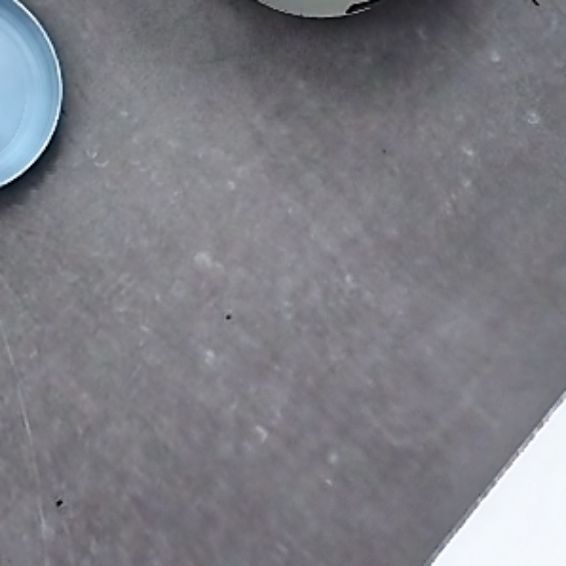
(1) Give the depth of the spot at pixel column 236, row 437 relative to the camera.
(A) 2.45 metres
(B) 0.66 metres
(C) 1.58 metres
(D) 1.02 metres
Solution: (C)
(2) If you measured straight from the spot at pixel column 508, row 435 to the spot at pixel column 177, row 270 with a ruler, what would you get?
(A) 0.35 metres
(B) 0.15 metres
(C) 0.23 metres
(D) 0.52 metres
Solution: (A)
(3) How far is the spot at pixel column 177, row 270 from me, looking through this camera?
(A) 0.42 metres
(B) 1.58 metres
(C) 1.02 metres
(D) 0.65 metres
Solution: (B)
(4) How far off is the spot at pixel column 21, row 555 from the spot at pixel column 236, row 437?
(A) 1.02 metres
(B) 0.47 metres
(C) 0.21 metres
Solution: (C)
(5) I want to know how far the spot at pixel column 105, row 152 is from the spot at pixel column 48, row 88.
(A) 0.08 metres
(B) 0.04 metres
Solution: (A)
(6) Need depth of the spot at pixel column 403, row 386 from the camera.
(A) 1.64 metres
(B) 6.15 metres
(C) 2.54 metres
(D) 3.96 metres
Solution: (A)
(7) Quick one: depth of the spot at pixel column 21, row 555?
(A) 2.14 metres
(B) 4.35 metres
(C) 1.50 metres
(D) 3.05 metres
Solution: (C)
